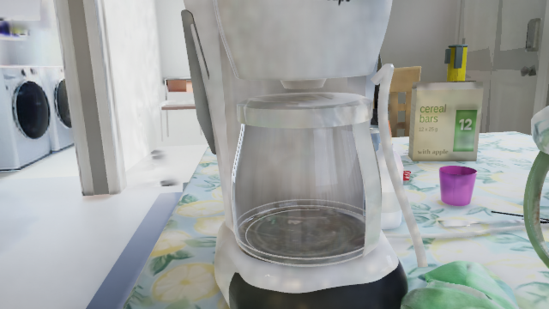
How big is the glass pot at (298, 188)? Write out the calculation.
Physical size ≈ 15.0 cm
Opposite edges: (306, 92), (306, 266)
Apparent size = 266 − 92 = 174 px
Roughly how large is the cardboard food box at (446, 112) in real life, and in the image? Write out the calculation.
Physical size ≈ 17.1 cm
Opposite edges: (443, 161), (448, 81)
Apparent size = √((448 − 443)² + (161 − 81)²) = 80 px
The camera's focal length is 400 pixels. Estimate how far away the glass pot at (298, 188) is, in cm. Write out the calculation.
Distance from the camera = focal length × physical size / apparent size = 400 × 15.0 / 174 = 34.5 cm
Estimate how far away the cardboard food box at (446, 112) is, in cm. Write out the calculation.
Distance from the camera = focal length × physical size / apparent size = 400 × 17.1 / 80 = 85.5 cm
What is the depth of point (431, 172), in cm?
79.4
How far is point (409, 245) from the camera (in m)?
0.50
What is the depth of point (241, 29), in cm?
31.3
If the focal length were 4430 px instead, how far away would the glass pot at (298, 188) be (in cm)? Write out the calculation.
Distance from the camera = focal length × physical size / apparent size = 4430 × 15.0 / 174 = 381.9 cm
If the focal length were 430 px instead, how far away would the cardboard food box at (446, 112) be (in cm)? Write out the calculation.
Distance from the camera = focal length × physical size / apparent size = 430 × 17.1 / 80 = 91.9 cm
